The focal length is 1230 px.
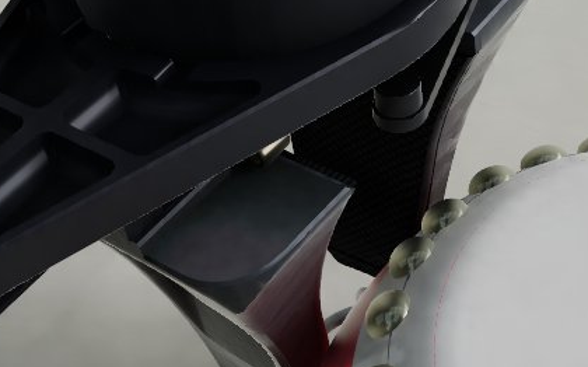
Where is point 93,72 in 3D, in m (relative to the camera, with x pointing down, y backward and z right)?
(-0.015, -0.169, -0.028)

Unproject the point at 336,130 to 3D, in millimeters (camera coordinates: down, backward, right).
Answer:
(-10, -236, 8)

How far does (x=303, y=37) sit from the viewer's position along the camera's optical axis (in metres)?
0.166

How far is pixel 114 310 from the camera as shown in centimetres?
31.5

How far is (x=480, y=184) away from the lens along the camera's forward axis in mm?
214

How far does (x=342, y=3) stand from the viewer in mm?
165

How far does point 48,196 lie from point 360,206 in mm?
95

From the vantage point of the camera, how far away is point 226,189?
18.1 centimetres

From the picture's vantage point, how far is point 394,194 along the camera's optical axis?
0.236 meters

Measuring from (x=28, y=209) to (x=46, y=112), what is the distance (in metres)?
0.014

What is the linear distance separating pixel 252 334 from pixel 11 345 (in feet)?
0.423

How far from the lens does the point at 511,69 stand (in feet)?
1.297

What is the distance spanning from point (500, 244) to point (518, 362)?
0.023 m

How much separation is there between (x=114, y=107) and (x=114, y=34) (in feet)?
0.037

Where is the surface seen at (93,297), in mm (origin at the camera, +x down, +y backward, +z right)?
(30, -317, -52)

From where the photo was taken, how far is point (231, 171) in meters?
0.183

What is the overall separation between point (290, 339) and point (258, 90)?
5.8 centimetres

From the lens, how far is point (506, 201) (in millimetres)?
204

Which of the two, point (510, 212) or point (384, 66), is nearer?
point (384, 66)
